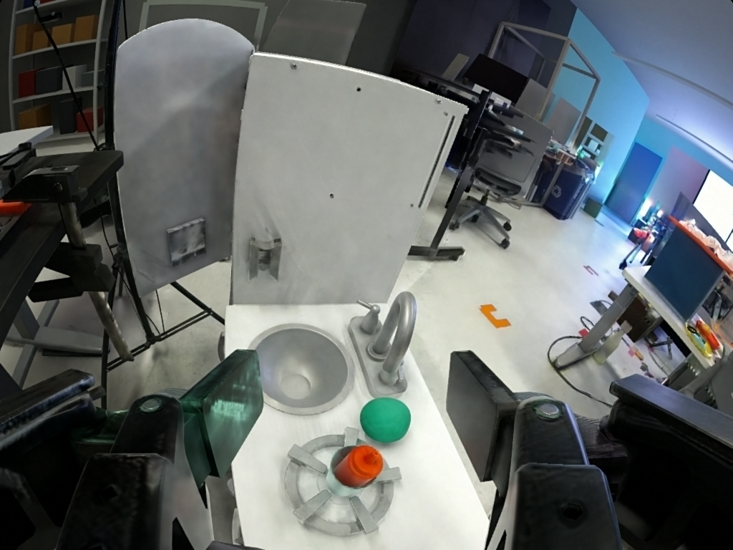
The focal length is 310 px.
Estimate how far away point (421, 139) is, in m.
0.402
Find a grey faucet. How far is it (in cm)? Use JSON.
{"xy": [405, 307], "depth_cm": 35.7}
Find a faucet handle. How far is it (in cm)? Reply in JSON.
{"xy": [371, 319], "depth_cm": 49.5}
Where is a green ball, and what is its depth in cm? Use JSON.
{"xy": [386, 426], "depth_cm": 34.6}
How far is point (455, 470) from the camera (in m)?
0.365
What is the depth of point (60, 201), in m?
0.162
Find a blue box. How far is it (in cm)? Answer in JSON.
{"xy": [682, 268], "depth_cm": 76.3}
